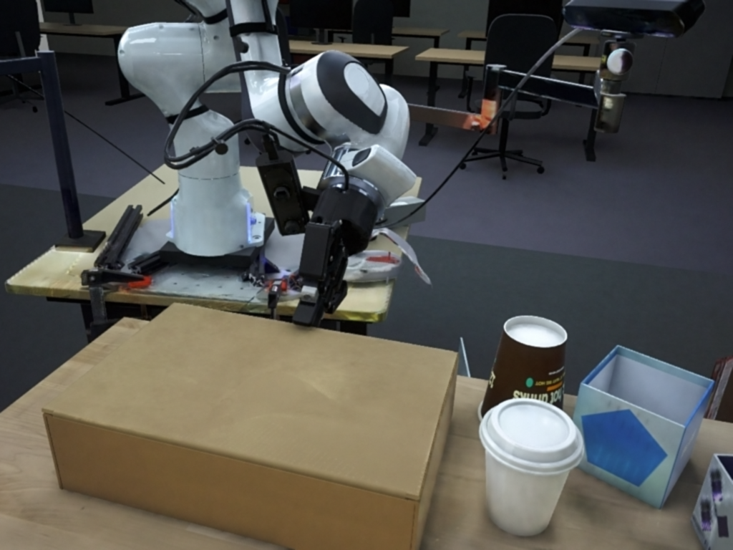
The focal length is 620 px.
### Distance, pixel [397, 242] to the brown cardboard box at [133, 440]? A rough figure will do.
Estimated: 72 centimeters.

### So how far away from us is the brown cardboard box at [133, 440] in this picture? A rough figure will do.
It's roughly 50 centimeters from the lens.

### Which of pixel [255, 372] and pixel [375, 536] is the camera farther from?
The more distant is pixel [255, 372].

### What's the as-the-crow-flies distance from pixel [474, 411] to pixel [694, 451]? A rough figure will do.
The distance is about 22 centimeters.

### how far pixel [255, 372] from pixel [335, 459]
A rough figure will do.
Somewhere around 14 centimeters.

### What is the distance between the camera and pixel [134, 213]? A rough figure will do.
I'd say 136 centimeters.

### Of pixel [474, 411] and pixel [397, 242], which one is farther from the camera?
Pixel [397, 242] is the farther one.

### Pixel [134, 213] and pixel [375, 536]: distance? A rough figure will do.
I get 108 centimeters.

